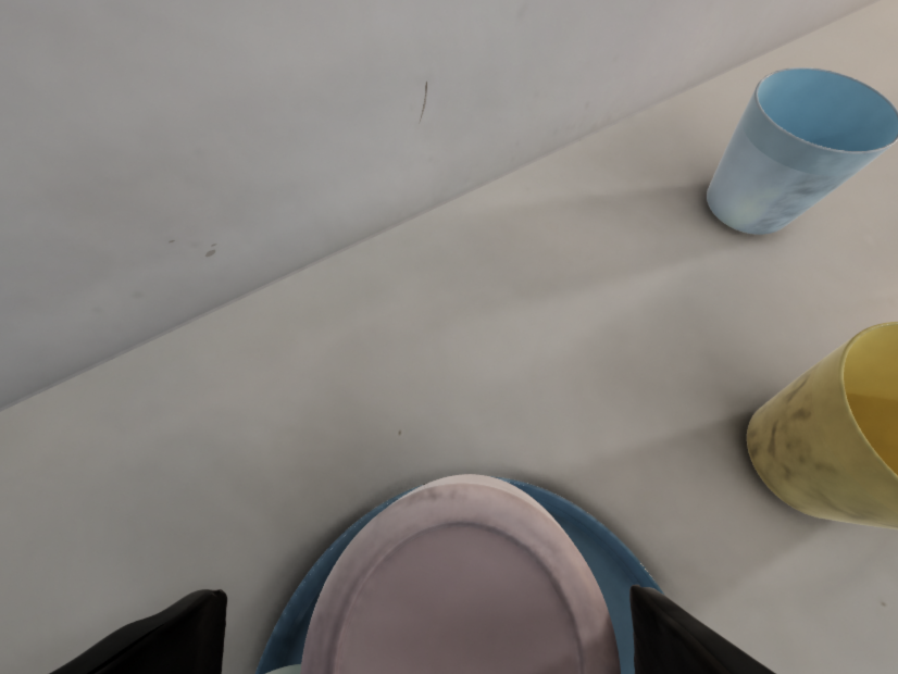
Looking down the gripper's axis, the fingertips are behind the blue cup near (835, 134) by 16 centimeters.
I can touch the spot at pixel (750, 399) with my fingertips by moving 17 centimeters right, 2 centimeters up and 15 centimeters forward.
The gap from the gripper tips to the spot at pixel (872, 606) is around 23 centimeters.
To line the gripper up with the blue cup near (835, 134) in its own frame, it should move 24 centimeters right and 18 centimeters up.
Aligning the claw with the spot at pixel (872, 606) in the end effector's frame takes 19 centimeters right and 6 centimeters down.
